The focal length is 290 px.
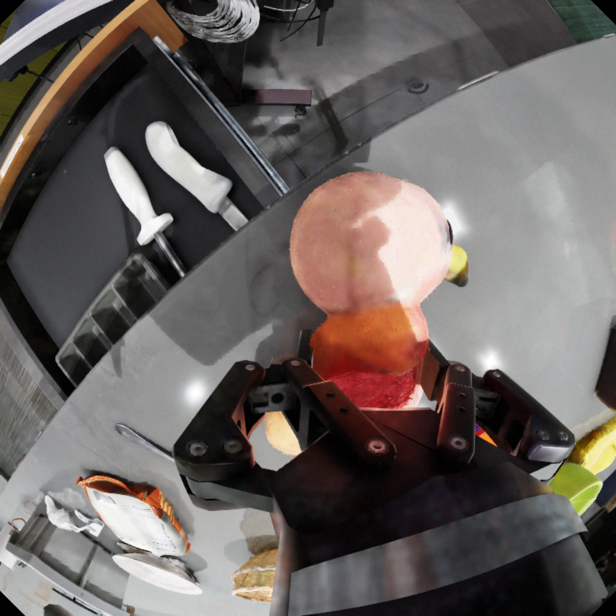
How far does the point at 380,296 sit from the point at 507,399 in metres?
0.073

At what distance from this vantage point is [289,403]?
0.119 meters

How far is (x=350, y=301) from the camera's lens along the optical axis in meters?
0.121

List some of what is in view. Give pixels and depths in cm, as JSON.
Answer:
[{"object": "white plate", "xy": [166, 581], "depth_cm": 40.6}, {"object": "fork", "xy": [148, 445], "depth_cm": 25.2}, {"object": "white crumpled paper", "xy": [61, 514], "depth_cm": 32.3}, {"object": "white handled sharpening steel", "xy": [129, 195], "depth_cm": 26.8}]

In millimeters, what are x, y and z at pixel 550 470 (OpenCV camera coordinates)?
(90, 60, 68)

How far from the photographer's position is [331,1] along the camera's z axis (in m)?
0.231

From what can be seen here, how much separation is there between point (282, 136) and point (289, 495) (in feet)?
3.728

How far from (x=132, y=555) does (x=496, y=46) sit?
2.213 metres

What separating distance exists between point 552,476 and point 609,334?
1.075 ft

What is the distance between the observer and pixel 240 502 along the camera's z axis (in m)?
0.069

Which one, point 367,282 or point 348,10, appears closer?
point 367,282

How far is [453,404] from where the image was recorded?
0.087 m

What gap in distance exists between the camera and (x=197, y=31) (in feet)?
0.956

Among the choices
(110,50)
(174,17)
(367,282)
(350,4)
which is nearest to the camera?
(367,282)

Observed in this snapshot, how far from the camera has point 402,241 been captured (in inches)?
4.23

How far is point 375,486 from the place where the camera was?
0.210 feet

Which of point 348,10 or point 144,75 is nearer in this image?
point 144,75

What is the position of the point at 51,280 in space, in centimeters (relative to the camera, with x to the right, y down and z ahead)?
(-39.5, -4.3, 31.9)
